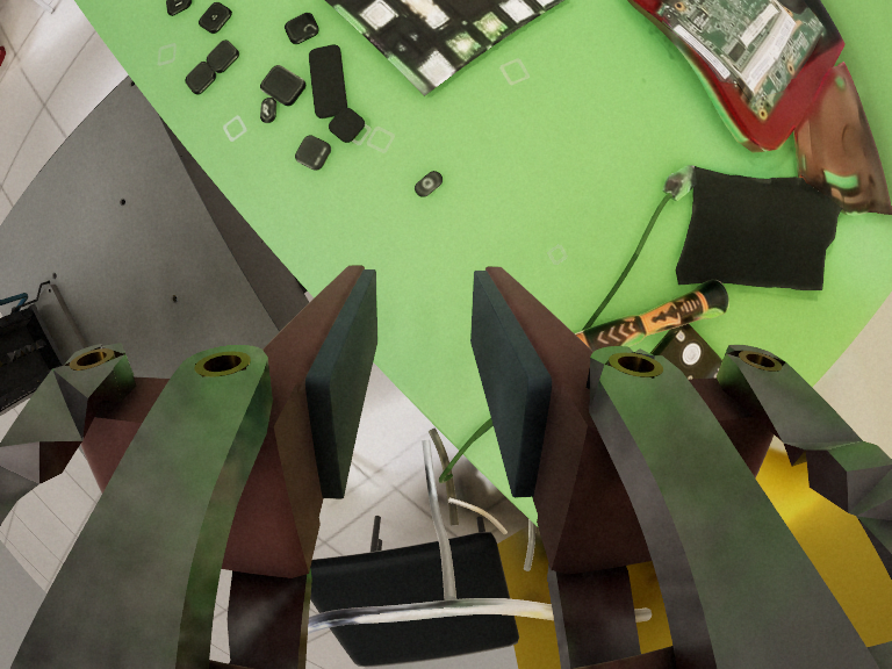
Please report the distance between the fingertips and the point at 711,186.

8.1 in

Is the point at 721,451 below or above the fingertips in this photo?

below

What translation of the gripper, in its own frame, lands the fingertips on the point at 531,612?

right: 4.1 in; down: 15.0 in; forward: 5.9 in

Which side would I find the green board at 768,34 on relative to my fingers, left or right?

right

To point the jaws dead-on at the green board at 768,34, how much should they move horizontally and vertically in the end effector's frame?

right: 7.8 in; up: 5.4 in

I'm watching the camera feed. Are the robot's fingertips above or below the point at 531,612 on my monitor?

above

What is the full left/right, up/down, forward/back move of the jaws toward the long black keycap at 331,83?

left: 1.8 in; up: 3.2 in; forward: 4.7 in

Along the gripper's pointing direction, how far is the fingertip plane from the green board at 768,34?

4.0 in

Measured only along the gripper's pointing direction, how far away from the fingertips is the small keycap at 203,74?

4.8 in

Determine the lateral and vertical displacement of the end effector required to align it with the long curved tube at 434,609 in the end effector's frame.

right: 0.1 in; down: 14.4 in

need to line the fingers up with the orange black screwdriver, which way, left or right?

right

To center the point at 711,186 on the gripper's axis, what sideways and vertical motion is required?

right: 6.5 in; up: 1.4 in

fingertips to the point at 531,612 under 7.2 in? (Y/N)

N

